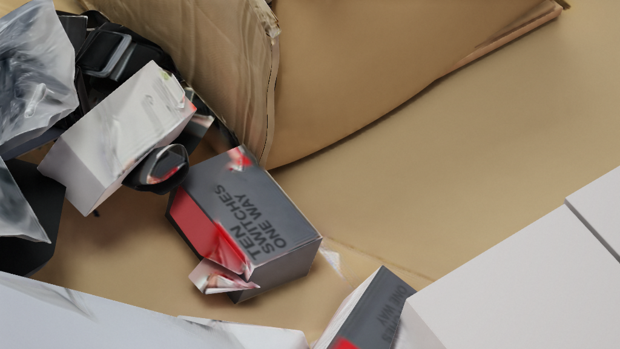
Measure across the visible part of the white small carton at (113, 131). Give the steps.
True span ≈ 4.3 cm
Opposite edges: (93, 107), (140, 161)
Apparent span = √((140 - 93)² + (161 - 107)²) = 72 px
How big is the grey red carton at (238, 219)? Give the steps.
True span ≈ 9.3 cm
Opposite edges: (212, 157), (269, 290)
Apparent span = √((269 - 212)² + (290 - 157)²) = 145 px
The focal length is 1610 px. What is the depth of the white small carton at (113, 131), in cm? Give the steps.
Distance from the camera = focal length × true span / apparent span = 1610 × 4.3 / 72 = 96.2 cm
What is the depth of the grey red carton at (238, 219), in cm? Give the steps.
Distance from the camera = focal length × true span / apparent span = 1610 × 9.3 / 145 = 103.3 cm
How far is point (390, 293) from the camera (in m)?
0.975
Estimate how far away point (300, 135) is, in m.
1.074
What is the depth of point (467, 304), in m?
0.839
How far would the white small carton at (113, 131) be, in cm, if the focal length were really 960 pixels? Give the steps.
Distance from the camera = focal length × true span / apparent span = 960 × 4.3 / 72 = 57.3 cm
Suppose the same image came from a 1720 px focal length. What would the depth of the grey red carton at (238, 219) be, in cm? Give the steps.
Distance from the camera = focal length × true span / apparent span = 1720 × 9.3 / 145 = 110.3 cm
